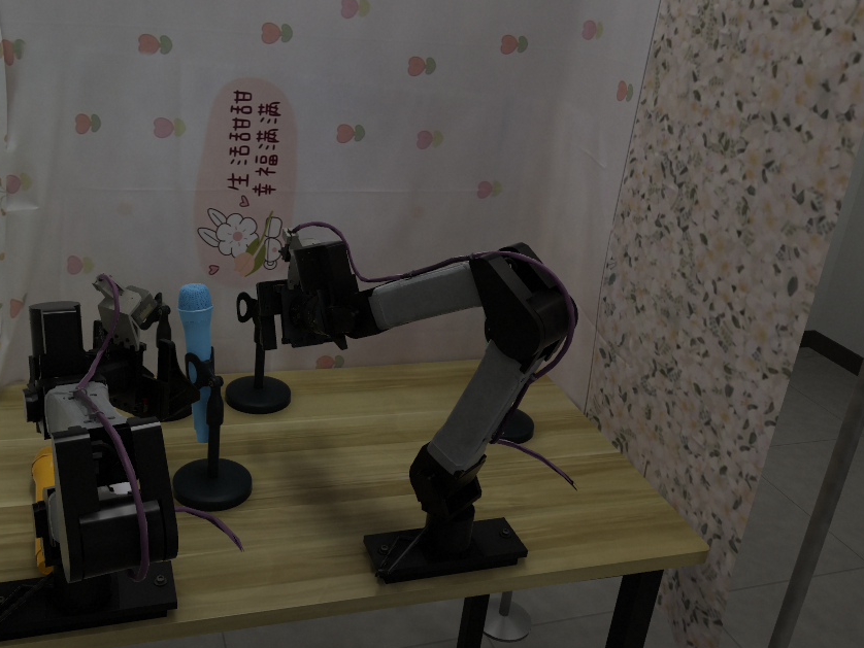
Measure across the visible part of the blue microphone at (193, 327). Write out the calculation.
Actual span ~ 9.7 cm
Edges: (192, 353), (195, 283)
Span in pixels = sqrt((195 - 192)**2 + (353 - 283)**2) = 70 px
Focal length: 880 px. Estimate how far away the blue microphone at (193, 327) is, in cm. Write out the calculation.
Distance = focal length * actual span / span in pixels = 880 * 9.7 / 70 = 121.9 cm
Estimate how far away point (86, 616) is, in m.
0.991
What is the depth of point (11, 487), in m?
1.229
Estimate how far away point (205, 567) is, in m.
1.117
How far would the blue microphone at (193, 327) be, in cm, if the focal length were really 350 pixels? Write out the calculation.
Distance = focal length * actual span / span in pixels = 350 * 9.7 / 70 = 48.5 cm
